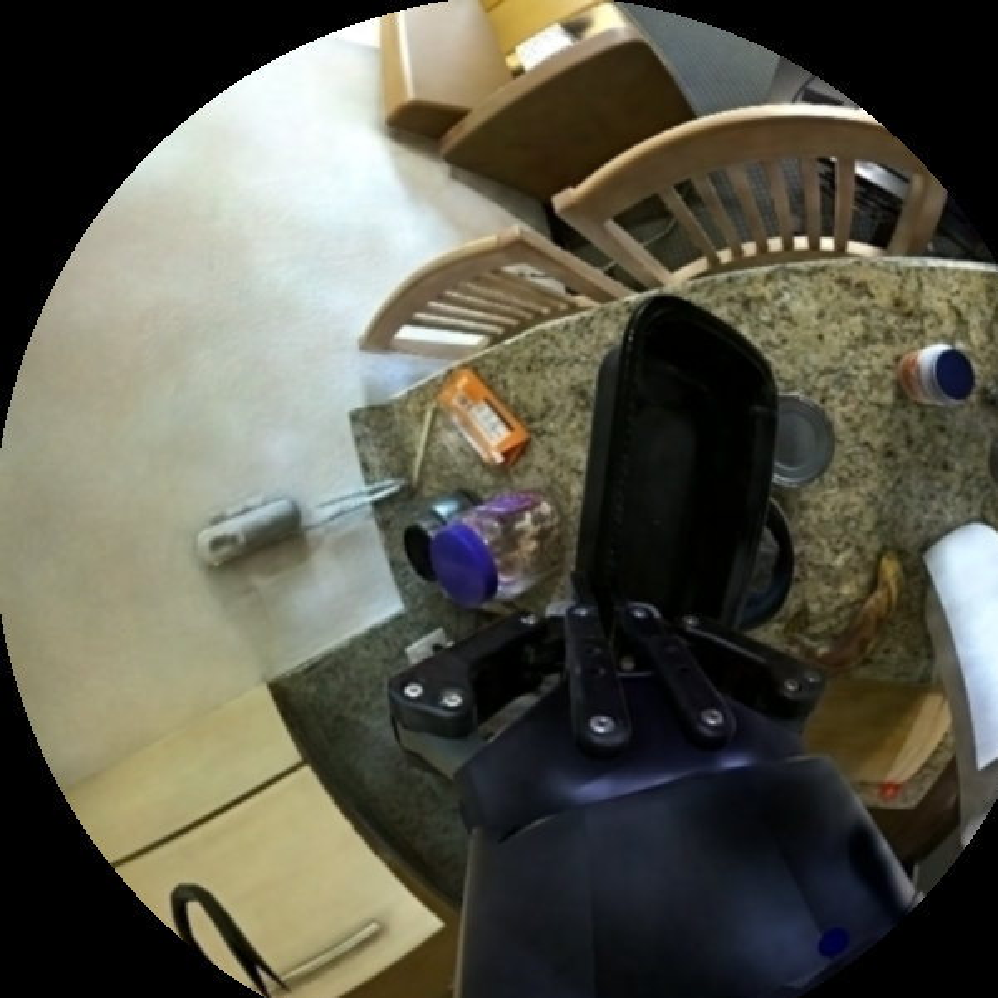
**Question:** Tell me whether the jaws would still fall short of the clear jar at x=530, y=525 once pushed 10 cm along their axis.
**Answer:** yes

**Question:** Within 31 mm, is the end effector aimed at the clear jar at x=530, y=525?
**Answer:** no

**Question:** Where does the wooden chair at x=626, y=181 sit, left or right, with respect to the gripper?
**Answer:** right

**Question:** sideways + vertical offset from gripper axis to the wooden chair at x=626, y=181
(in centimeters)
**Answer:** right 7 cm and up 36 cm

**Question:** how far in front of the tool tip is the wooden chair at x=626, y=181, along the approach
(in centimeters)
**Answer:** 21 cm

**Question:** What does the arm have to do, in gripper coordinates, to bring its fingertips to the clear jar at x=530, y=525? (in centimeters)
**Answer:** left 3 cm, down 6 cm and forward 32 cm

